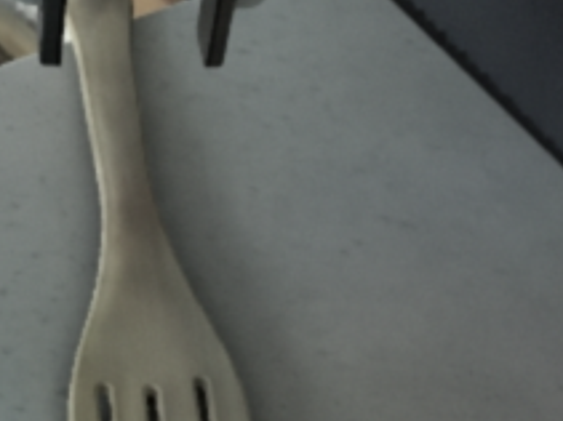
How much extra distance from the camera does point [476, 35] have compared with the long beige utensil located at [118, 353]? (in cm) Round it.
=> Something like 15 centimetres.
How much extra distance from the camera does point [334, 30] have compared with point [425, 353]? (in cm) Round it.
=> Something like 11 centimetres.
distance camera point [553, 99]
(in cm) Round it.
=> The depth is 74 centimetres.
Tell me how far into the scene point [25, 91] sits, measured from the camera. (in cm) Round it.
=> Looks like 71 centimetres.
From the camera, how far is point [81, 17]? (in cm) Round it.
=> It's about 74 centimetres away.
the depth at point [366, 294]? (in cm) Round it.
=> It's 67 centimetres away.
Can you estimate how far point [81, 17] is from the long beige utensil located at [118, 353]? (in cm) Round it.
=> Close to 18 centimetres.
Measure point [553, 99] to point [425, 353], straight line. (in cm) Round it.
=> It comes to 14 centimetres.
